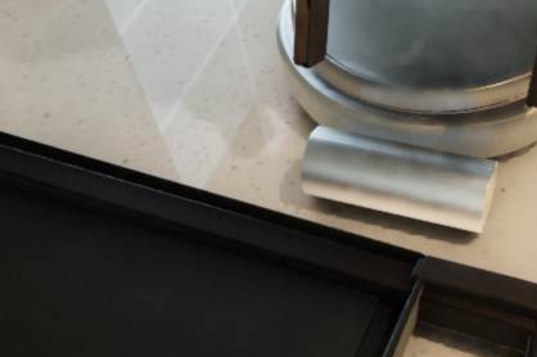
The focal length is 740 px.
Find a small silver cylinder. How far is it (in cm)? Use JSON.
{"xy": [373, 163], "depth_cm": 31.2}
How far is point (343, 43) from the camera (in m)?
0.336
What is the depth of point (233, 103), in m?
0.382
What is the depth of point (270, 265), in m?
0.306
